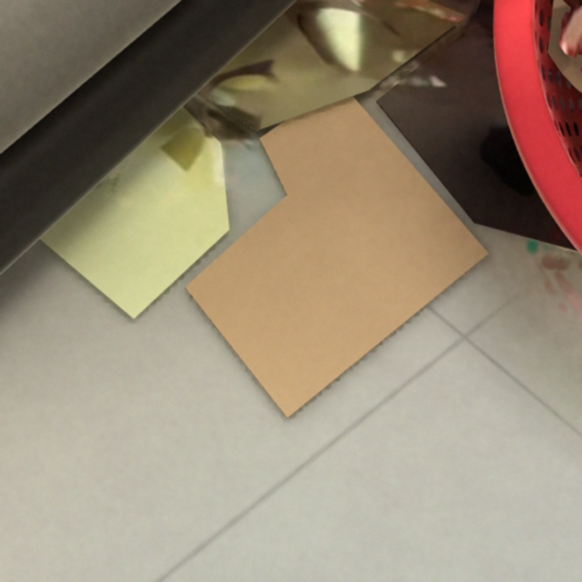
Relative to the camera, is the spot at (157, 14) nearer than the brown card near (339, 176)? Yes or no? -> Yes
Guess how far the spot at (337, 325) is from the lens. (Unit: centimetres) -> Approx. 76.0 centimetres
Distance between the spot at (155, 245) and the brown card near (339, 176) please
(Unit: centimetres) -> Approx. 13.0 centimetres
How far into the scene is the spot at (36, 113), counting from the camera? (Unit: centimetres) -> Approx. 66.3 centimetres
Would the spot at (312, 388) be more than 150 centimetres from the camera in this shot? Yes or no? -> No
